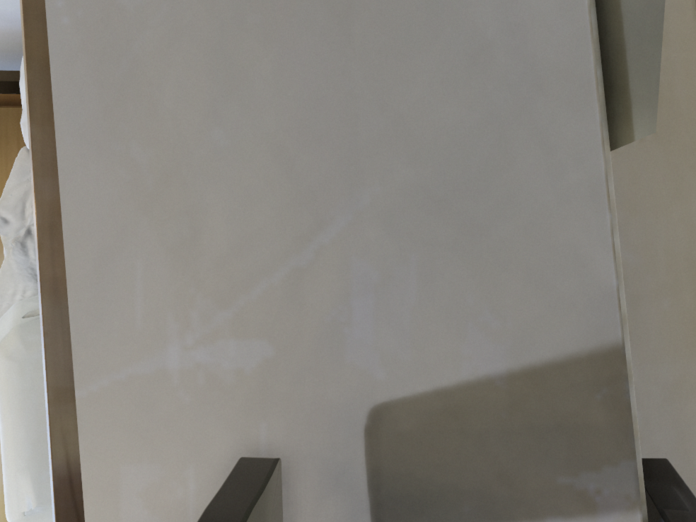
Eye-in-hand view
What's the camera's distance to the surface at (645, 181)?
That's 30 centimeters.

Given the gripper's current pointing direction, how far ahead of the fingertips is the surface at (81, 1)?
The surface at (81, 1) is 4 centimeters ahead.

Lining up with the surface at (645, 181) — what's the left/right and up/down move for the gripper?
Correction is 6 centimeters right and 6 centimeters up.

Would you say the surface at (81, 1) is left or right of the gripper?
Should be left.

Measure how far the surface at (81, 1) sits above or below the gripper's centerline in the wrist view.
Estimate: 10 centimeters up.

